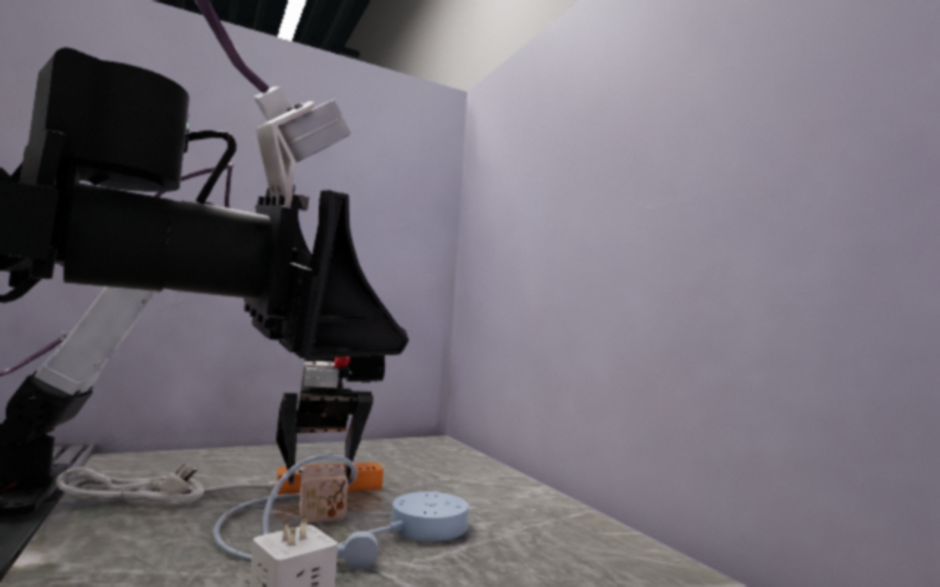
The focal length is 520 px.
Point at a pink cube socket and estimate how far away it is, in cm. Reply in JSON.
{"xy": [320, 487], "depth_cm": 68.6}
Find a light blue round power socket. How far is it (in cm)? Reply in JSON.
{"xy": [448, 517], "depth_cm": 65.1}
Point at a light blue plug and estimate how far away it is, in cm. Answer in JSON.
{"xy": [359, 555], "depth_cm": 56.5}
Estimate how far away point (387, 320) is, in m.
0.359
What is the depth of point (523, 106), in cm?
109.5
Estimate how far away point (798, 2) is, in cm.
58.6
